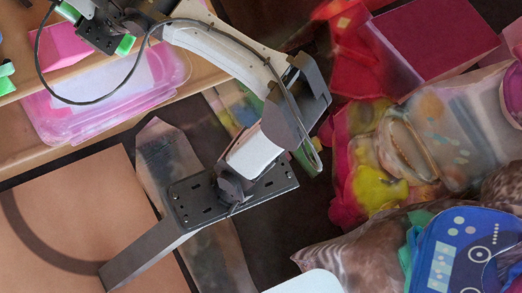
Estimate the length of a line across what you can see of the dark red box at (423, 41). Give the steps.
True span ≈ 21.4 cm
Opposite edges: (370, 68), (480, 14)
Span in the image = √((480 - 370)² + (68 - 14)²) = 123 px
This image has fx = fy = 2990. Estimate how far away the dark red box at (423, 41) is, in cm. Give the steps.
Distance = focal length · true span / span in the image = 2990 · 21.4 / 123 = 520.2 cm
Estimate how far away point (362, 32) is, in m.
5.198
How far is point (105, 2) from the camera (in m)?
4.229
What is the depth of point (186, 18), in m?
4.158
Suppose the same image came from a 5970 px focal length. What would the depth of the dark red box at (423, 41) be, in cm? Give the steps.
Distance = focal length · true span / span in the image = 5970 · 21.4 / 123 = 1038.7 cm
